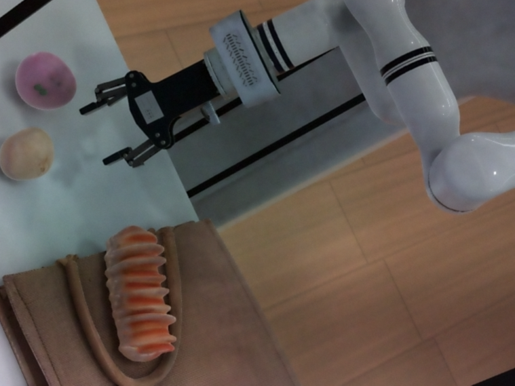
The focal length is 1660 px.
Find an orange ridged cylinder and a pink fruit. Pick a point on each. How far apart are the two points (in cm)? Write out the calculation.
Orange ridged cylinder: pixel (147, 327), depth ≈ 176.8 cm
Pink fruit: pixel (36, 87), depth ≈ 181.4 cm
Offset in the image plane ≈ 28.5 cm
Depth offset = 181.4 − 176.8 = 4.6 cm
Straight-line distance = √(offset in the image plane² + depth offset²) = √(28.5² + 4.6²) = 28.9 cm
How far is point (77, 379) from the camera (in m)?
1.71
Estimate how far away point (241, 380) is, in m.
1.88
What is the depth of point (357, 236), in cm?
355.3
